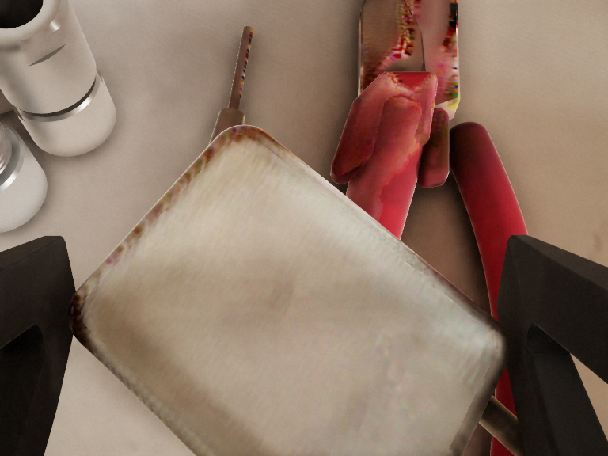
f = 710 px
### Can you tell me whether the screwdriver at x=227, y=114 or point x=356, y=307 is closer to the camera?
I'd say point x=356, y=307.

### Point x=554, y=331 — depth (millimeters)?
It's 87 millimeters away.

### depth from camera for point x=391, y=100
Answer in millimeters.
It's about 196 millimeters away.

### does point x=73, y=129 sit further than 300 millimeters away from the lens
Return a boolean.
False

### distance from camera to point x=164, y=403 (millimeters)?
97 millimeters or so.

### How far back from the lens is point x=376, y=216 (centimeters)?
I'd say 18.1 centimeters.

